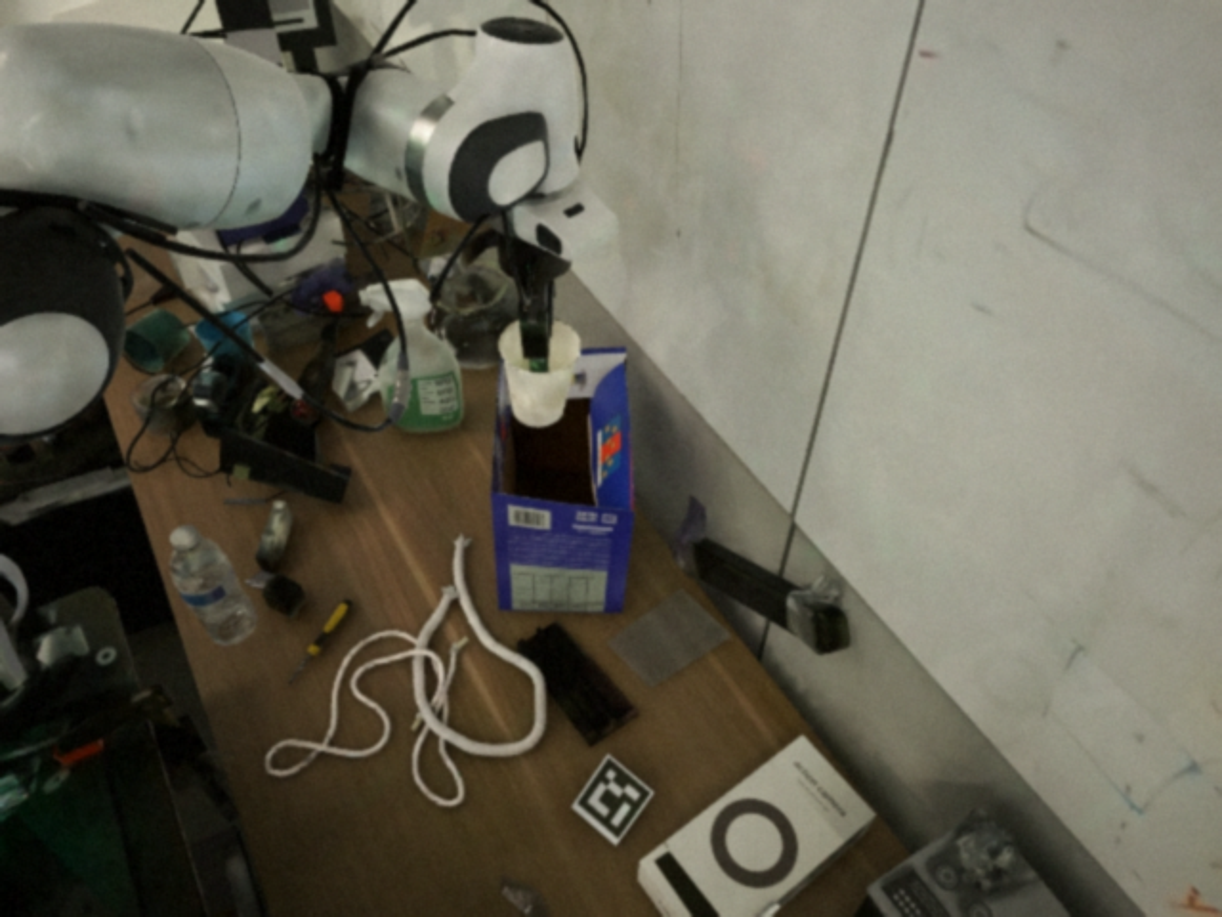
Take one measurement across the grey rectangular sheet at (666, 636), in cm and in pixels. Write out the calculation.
Actual span ≈ 8.8 cm
Edges: (648, 611), (687, 664)
Apparent span = √((687 − 648)² + (664 − 611)²) = 66 px
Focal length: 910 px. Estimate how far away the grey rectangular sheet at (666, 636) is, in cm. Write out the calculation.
Distance = focal length × actual span ÷ apparent span = 910 × 8.8 ÷ 66 = 121.3 cm
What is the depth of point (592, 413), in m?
1.18
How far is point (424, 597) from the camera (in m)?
1.20
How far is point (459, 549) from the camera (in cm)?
123.1
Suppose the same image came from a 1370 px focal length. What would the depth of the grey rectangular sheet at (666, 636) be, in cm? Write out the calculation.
Distance = focal length × actual span ÷ apparent span = 1370 × 8.8 ÷ 66 = 182.7 cm
